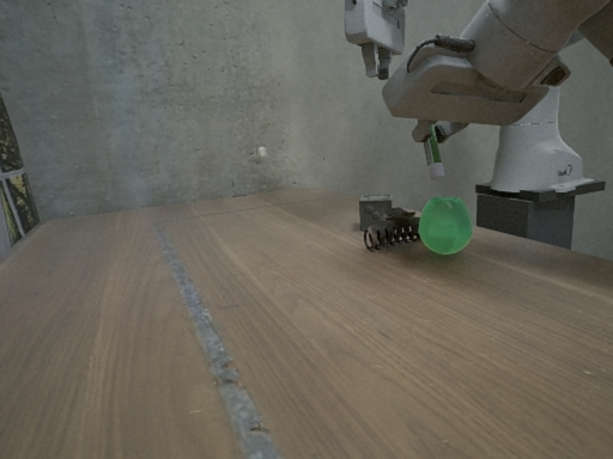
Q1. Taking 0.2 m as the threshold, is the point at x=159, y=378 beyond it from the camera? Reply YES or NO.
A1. YES

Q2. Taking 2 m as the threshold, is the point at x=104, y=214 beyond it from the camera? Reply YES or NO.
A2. NO

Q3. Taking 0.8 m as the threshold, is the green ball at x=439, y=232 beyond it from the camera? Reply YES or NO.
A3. NO

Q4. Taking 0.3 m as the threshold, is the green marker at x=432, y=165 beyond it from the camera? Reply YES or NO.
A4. YES

